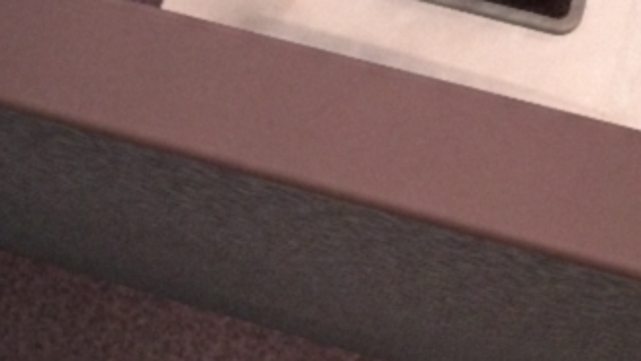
### Please report the distance between the lens and the spot at pixel (318, 44). Measure in m. A rough figure will do.
~0.55 m

### Please report the distance between the lens and the spot at pixel (6, 318). Measure in m. A rough figure will do.
~1.19 m

### Please report the distance between the lens and the spot at pixel (489, 77). Measure in m. A rough figure will do.
~0.54 m

### Please report the distance between the lens and the spot at pixel (157, 183). Measure in m. A rough figure will do.
~0.38 m

### Please report the distance between the lens and the spot at pixel (295, 112). Measure in m. A rough figure will do.
~0.30 m

